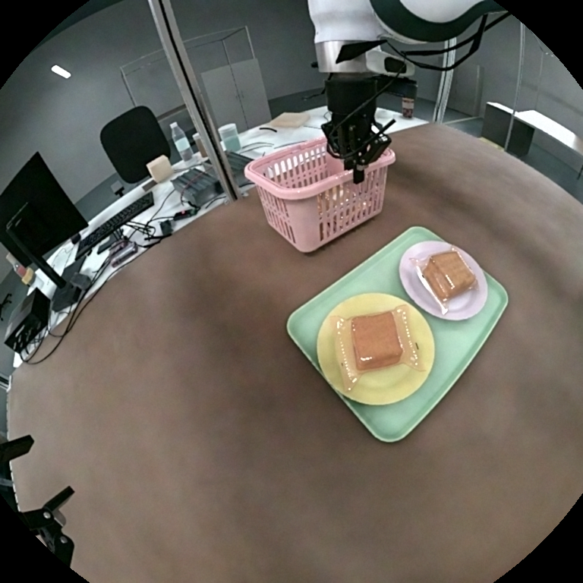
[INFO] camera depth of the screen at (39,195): 43.2 centimeters
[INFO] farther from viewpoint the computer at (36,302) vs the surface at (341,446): the computer at (36,302)
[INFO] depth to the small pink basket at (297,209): 38.8 centimeters
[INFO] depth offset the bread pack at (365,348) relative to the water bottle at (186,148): -59.9 centimeters
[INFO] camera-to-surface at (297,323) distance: 41.4 centimeters
